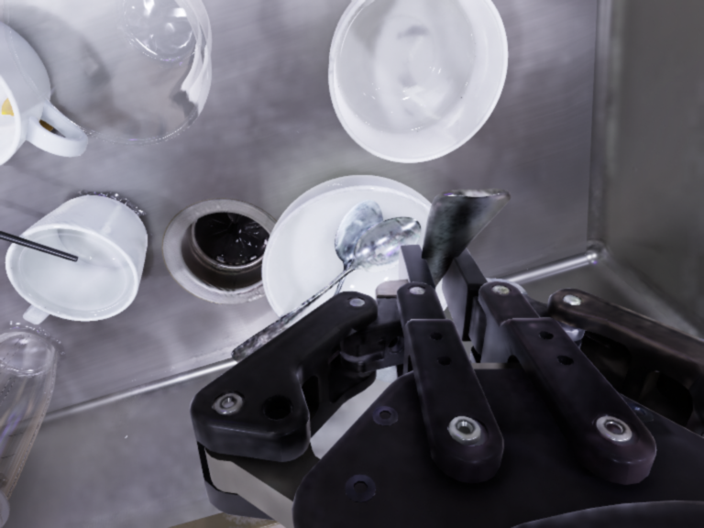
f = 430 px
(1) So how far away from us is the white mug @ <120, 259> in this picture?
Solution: About 0.323 m.
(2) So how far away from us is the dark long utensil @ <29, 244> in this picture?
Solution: About 0.296 m.
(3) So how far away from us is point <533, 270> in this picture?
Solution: About 0.446 m.
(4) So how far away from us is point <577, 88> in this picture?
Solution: About 0.349 m.
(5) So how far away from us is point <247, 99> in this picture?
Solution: About 0.332 m.
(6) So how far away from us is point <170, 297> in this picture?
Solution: About 0.428 m.
